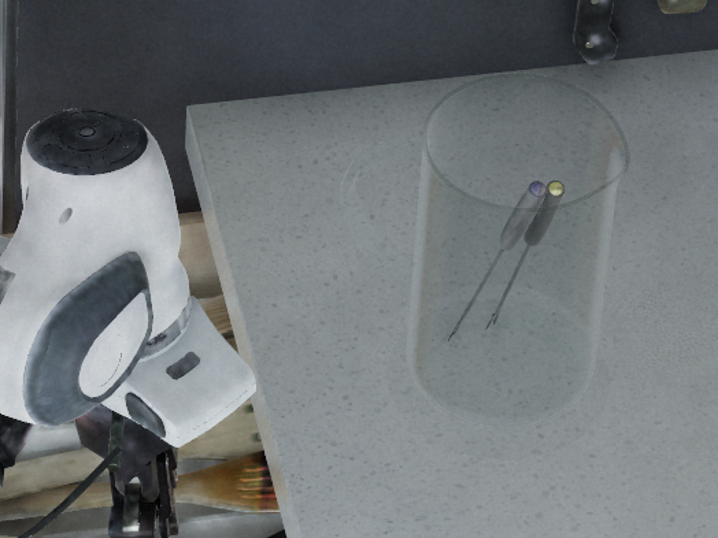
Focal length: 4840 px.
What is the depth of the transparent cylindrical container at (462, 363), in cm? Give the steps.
Physical size ≈ 23.3 cm
Edge pixels: (460, 452), (494, 75)
Size in pixels = √((494 - 460)² + (452 - 75)²) = 379 px
Distance = focal length × physical size / size in pixels = 4840 × 23.3 / 379 = 297.6 cm
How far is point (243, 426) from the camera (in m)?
3.083
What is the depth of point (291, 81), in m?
3.122
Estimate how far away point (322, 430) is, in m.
2.930
